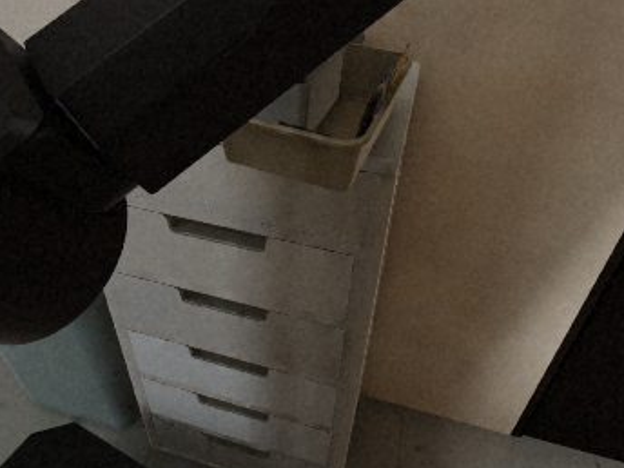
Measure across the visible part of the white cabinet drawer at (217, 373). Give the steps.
Real size ≈ 41.6 cm
Endpoints: (132, 349), (333, 406)
Size in the image = √((333 - 132)² + (406 - 349)²) = 209 px
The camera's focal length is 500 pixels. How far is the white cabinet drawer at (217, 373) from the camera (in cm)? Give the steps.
Distance = focal length × real size / size in the image = 500 × 41.6 / 209 = 99.5 cm
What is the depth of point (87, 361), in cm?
112.8
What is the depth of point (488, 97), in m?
0.838
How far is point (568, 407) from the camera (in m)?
1.238
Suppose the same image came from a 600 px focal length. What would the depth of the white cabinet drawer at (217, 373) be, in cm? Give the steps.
Distance = focal length × real size / size in the image = 600 × 41.6 / 209 = 119.4 cm
